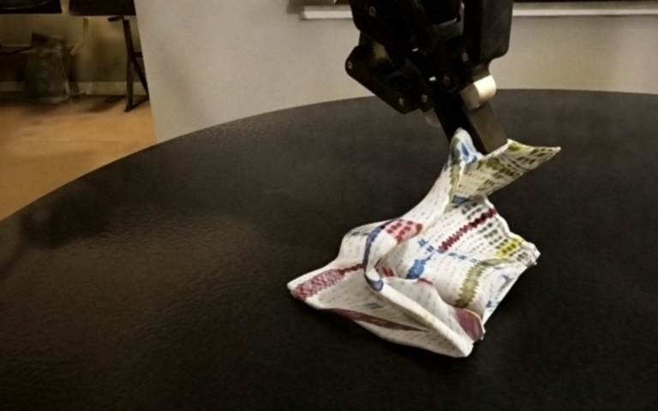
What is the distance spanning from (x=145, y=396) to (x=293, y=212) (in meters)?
0.205

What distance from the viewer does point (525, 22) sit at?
3.379 feet

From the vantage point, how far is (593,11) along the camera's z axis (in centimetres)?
100.8

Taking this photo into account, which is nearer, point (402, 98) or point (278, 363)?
point (278, 363)

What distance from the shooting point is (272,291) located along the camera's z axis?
32.4 centimetres

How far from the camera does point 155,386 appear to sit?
25.3 cm

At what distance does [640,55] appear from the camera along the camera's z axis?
3.415ft

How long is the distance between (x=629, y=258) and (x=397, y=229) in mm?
191

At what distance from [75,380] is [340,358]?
0.428 feet

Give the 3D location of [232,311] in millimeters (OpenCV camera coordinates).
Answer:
(-56, 62, 307)

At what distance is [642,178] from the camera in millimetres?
483

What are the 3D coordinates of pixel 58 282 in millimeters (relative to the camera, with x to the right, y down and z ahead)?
(-173, 49, 337)

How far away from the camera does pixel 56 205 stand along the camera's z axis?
1.451 feet

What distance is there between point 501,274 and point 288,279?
13.0 cm

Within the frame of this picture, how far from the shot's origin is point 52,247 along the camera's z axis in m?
0.378

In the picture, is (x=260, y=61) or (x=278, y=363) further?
(x=260, y=61)

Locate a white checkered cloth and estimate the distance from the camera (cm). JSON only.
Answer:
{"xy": [415, 276], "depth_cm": 28.8}

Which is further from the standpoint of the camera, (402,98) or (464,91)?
(402,98)
